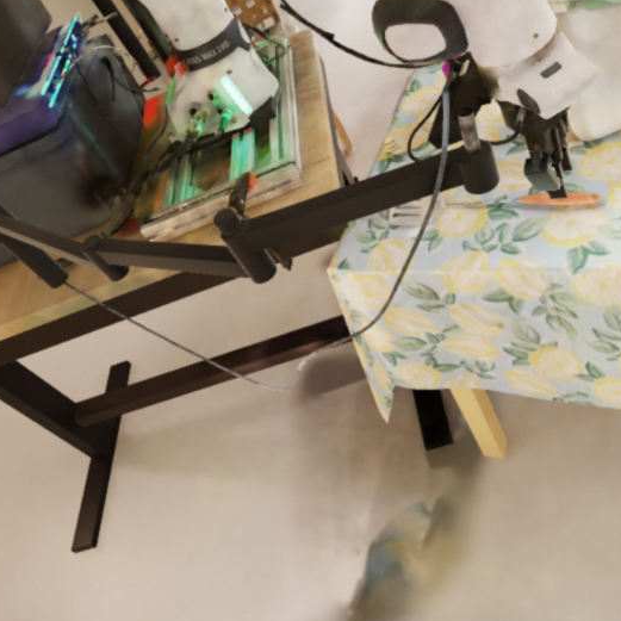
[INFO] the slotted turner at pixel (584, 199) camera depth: 0.76 m.
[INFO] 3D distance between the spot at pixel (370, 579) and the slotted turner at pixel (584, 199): 0.98 m.
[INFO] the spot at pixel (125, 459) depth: 1.91 m.
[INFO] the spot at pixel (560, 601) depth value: 1.18 m.
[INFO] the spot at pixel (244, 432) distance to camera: 1.77 m.
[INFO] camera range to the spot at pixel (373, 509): 1.46 m.
